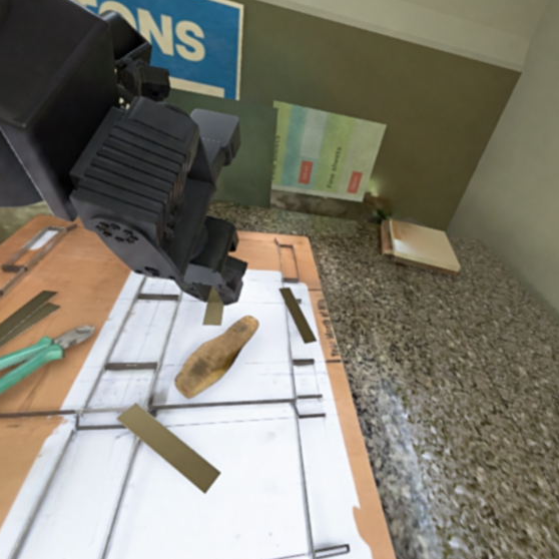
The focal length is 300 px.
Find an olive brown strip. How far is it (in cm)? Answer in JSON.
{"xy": [179, 449], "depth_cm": 33.5}
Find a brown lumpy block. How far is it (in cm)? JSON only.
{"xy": [197, 365], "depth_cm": 39.9}
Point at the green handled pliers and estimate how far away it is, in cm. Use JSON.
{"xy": [48, 346], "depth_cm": 39.5}
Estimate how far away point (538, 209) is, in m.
0.97
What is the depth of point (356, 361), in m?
0.51
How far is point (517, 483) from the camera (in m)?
0.40
